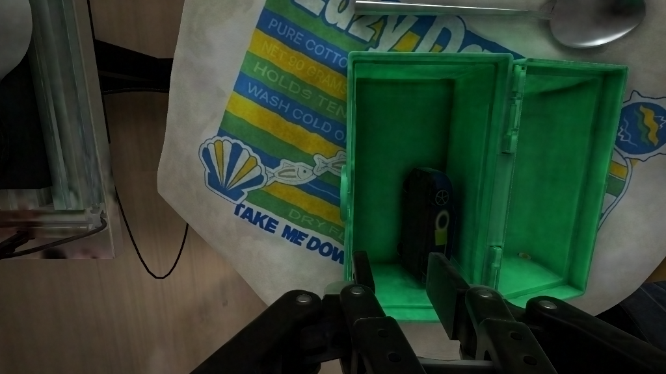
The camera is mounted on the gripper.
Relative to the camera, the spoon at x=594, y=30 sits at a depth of 202 millimeters.
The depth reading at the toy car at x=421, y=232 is 208 millimeters.
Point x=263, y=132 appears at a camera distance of 224 millimeters.
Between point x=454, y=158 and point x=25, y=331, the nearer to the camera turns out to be point x=454, y=158.
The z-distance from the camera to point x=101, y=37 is 1128 millimeters.
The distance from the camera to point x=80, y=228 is 434 millimeters.
